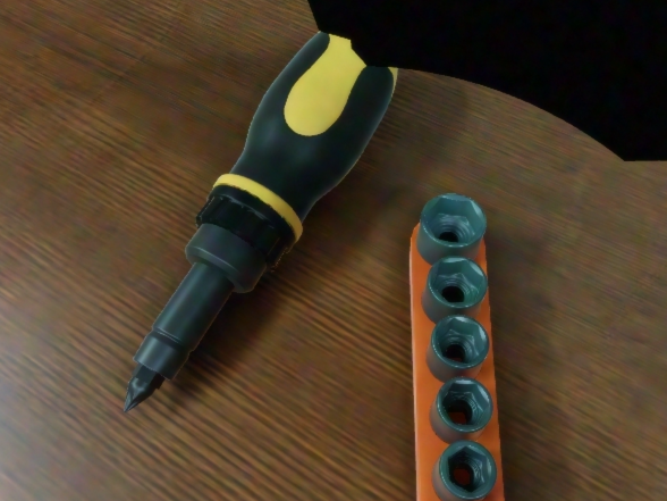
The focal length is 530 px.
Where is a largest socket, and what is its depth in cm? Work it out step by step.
Position in the image: (438, 233)
Opposite edges: (419, 224), (483, 237)
Apparent size = √((483 - 419)² + (237 - 224)²) = 65 px
True size ≈ 1.5 cm
Depth = focal length × true size / apparent size = 530 × 1.5 / 65 = 12.2 cm
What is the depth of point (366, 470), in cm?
11.9
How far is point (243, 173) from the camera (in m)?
0.129
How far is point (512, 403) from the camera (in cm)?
12.6
